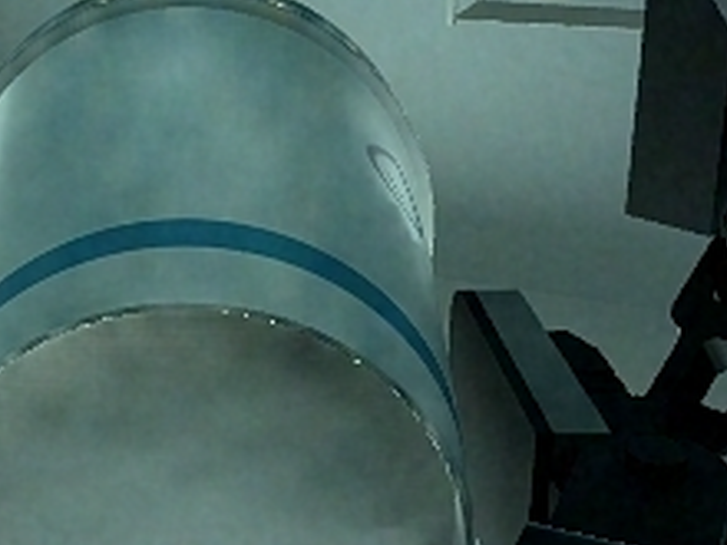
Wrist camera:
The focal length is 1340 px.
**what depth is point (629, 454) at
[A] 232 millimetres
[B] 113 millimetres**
B

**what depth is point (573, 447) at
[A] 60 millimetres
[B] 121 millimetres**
B

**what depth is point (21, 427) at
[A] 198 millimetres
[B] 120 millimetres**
B

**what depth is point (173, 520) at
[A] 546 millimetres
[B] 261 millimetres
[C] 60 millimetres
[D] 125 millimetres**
D

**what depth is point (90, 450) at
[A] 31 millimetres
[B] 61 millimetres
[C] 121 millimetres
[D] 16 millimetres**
C

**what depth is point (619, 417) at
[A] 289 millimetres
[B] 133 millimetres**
B

